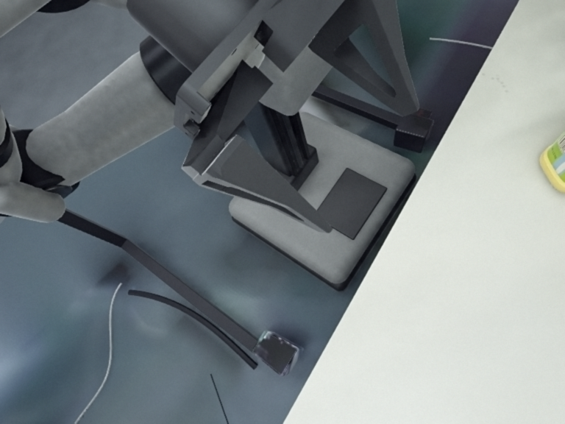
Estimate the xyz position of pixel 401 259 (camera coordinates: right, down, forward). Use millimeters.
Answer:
(156, 62, 454)

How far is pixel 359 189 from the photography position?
3.591ft

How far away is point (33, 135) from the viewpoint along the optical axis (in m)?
0.354

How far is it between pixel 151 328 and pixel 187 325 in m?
0.143

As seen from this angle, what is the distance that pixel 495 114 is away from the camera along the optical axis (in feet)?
1.638

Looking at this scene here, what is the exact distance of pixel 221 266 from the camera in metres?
1.310

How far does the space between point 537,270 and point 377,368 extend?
22.6 centimetres

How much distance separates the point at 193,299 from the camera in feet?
3.907

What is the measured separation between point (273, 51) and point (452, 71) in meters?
1.508

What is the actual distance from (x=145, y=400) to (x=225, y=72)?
4.334ft

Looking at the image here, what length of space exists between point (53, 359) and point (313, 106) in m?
1.436

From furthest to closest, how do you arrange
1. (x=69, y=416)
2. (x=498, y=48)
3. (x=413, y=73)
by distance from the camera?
(x=413, y=73)
(x=69, y=416)
(x=498, y=48)

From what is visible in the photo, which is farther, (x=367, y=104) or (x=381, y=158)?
(x=367, y=104)

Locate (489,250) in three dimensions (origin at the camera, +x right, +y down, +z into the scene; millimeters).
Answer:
(260, 49, 435)

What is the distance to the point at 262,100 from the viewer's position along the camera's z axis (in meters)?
0.644

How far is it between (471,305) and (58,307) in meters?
1.516

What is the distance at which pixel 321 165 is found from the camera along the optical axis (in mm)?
1161

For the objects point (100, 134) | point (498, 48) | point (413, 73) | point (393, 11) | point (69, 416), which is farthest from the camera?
point (413, 73)

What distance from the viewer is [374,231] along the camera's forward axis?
1068 millimetres

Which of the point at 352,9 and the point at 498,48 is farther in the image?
the point at 498,48

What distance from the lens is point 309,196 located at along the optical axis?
44.49 inches

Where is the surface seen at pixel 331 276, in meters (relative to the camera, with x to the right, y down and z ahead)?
(0.146, 0.192, 1.034)

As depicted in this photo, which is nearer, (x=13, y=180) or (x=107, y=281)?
(x=13, y=180)
